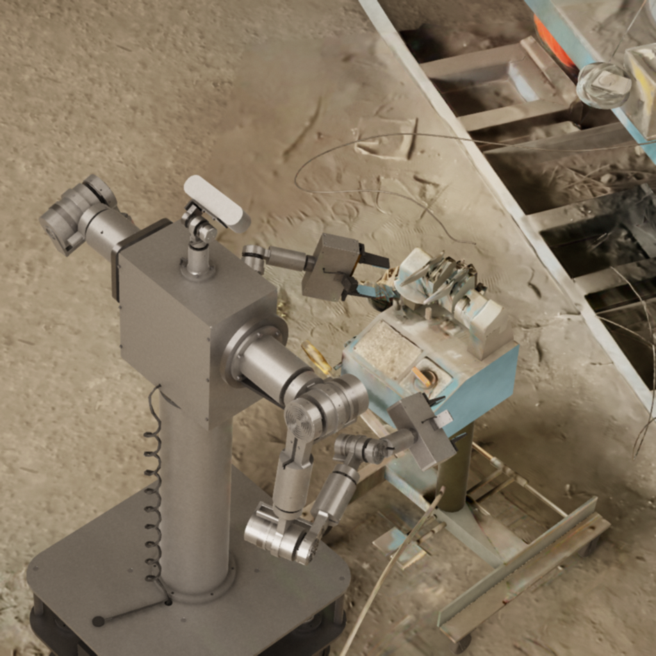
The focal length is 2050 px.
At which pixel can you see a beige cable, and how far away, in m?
[397,554], 5.015 m

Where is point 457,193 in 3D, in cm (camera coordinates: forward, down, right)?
(629.1, -41.3, 39.7)

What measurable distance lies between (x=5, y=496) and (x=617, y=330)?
1.80 m

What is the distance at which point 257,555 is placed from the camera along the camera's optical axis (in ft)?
15.47

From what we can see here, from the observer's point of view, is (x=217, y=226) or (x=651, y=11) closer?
(x=651, y=11)

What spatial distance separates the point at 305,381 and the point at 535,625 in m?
1.50

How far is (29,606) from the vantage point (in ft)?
16.70

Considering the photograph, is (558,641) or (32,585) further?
(558,641)

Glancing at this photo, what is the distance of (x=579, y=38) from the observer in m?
5.52

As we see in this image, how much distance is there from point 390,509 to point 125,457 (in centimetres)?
72.4

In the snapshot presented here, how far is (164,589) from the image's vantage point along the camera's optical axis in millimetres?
4586

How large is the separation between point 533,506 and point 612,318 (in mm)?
692

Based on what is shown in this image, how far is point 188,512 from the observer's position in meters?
4.42

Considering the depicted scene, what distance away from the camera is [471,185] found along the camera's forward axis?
6315 millimetres

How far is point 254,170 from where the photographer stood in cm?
636.4

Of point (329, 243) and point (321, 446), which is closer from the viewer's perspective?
point (329, 243)

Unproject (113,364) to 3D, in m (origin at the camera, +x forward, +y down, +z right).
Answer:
(5.720, 0.103, -0.601)

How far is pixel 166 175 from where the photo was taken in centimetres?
632.7

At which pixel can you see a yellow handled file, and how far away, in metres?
(321,363), 4.658 metres
